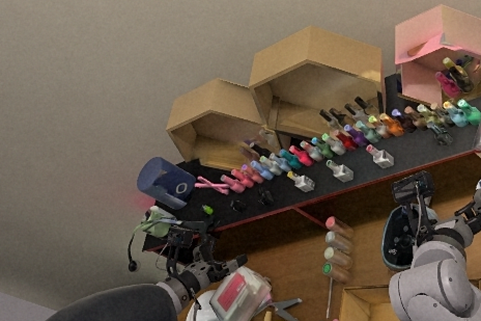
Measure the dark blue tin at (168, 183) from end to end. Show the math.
Real size ≈ 17.6 cm
Edge pixels: (141, 169), (192, 196)
Size in pixels = √((192 − 141)² + (196 − 169)²) = 58 px
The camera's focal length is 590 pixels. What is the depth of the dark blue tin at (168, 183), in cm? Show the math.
Distance from the camera = focal length × real size / size in pixels = 590 × 17.6 / 58 = 179.0 cm
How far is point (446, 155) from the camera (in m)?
1.261
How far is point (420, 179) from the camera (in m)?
0.968
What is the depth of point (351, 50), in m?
1.310
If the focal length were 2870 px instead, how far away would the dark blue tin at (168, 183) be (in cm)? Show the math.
Distance from the camera = focal length × real size / size in pixels = 2870 × 17.6 / 58 = 870.9 cm
